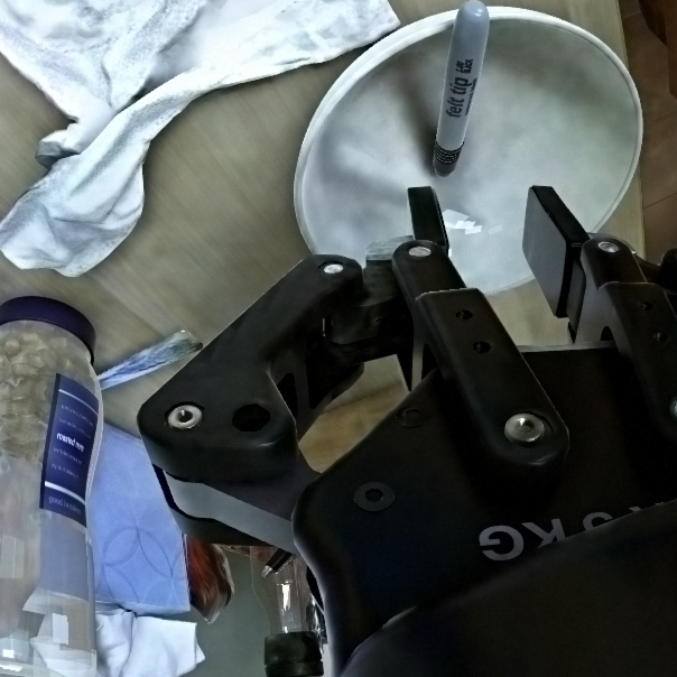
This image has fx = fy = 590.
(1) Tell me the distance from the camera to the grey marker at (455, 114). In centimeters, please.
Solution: ~19.5 cm
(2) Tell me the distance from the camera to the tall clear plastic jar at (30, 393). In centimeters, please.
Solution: ~25.5 cm
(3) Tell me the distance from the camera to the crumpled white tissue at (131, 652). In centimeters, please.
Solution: ~38.1 cm
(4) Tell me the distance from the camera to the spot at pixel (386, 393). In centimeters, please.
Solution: ~42.9 cm
